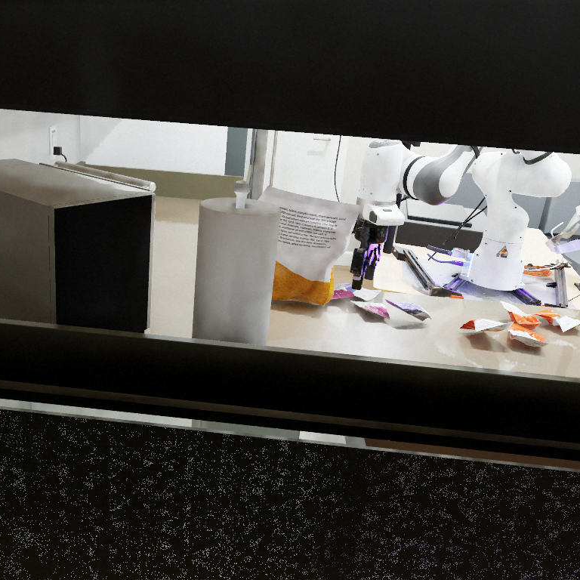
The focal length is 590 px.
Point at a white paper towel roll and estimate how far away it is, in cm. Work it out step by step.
Position in the image: (234, 223)
Endpoints: (196, 256), (274, 265)
Apparent size = sqrt((274 - 196)^2 + (265 - 256)^2) = 79 px
Actual size: about 12.8 cm
Depth = focal length * actual size / apparent size = 590 * 12.8 / 79 = 95.6 cm
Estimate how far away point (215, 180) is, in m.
2.339
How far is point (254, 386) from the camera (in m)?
0.926
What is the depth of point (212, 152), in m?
2.323
